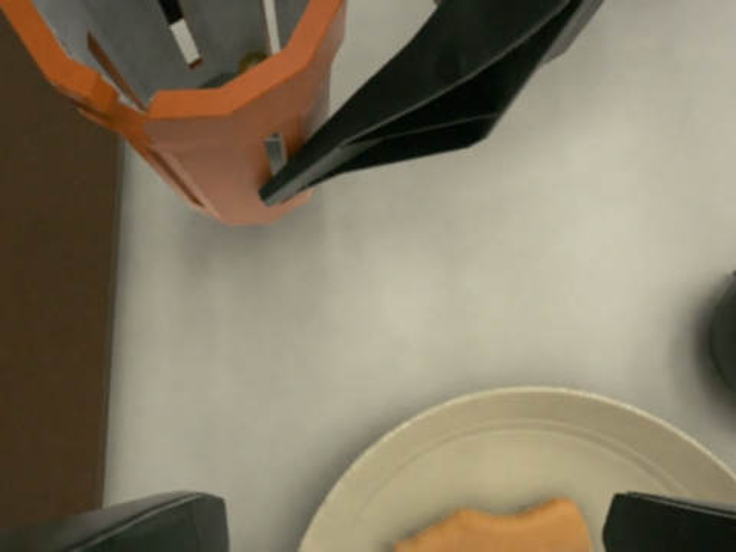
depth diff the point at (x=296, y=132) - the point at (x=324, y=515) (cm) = -6.5
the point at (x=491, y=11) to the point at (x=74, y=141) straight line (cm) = 23.8
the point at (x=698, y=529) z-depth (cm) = 7.2
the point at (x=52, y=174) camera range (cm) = 28.8
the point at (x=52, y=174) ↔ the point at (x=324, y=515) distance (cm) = 20.8
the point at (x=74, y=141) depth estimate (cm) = 29.2
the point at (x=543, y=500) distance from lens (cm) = 25.9
